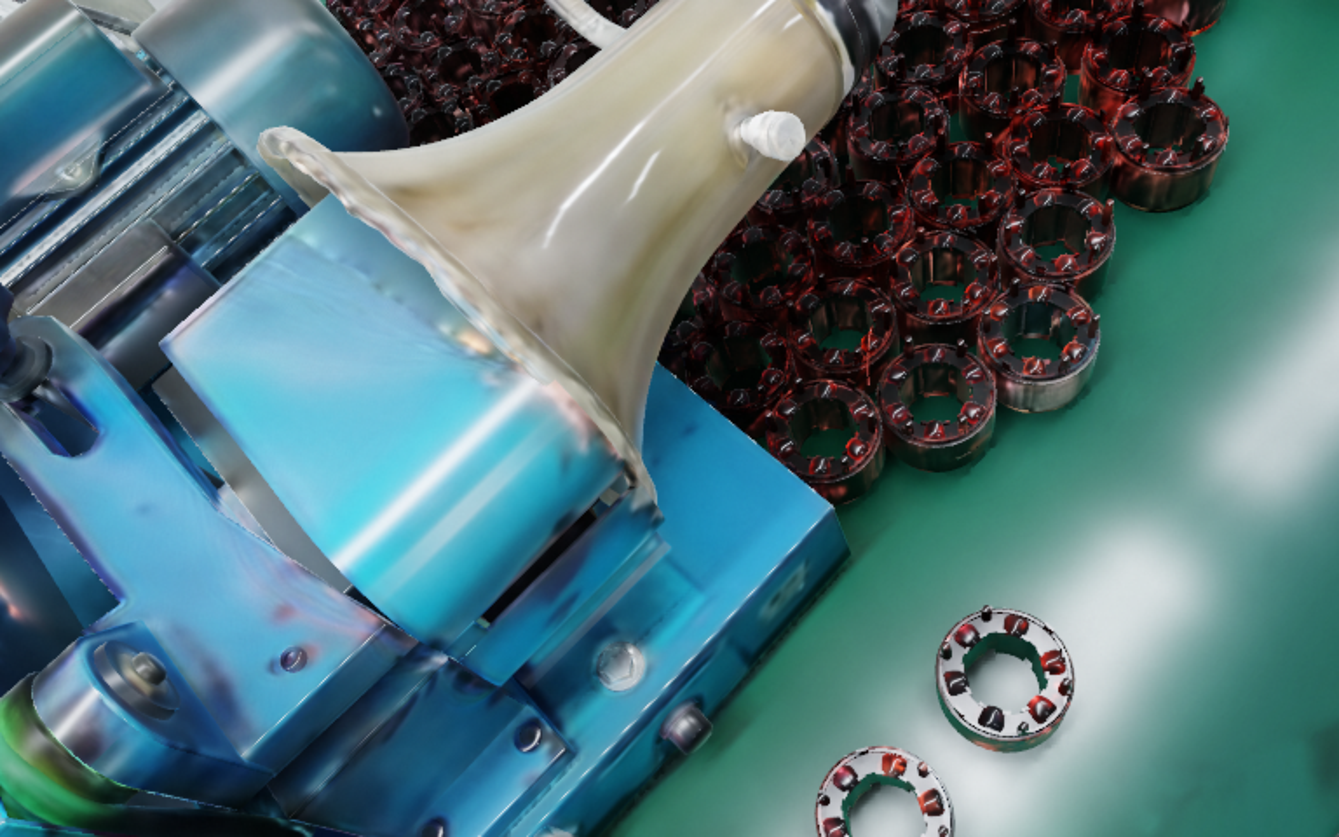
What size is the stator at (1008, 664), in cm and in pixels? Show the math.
True size ≈ 5.3 cm
Endpoints: (976, 746), (1029, 613)
Size in the image = sqrt((1029 - 976)^2 + (746 - 613)^2) = 143 px
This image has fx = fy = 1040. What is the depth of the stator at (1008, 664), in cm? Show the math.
Distance = focal length * true size / size in the image = 1040 * 5.3 / 143 = 38.5 cm
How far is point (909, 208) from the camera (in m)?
0.481
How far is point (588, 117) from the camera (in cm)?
34.3
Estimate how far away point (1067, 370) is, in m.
0.426
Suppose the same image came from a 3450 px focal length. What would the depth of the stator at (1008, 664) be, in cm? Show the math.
Distance = focal length * true size / size in the image = 3450 * 5.3 / 143 = 127.9 cm
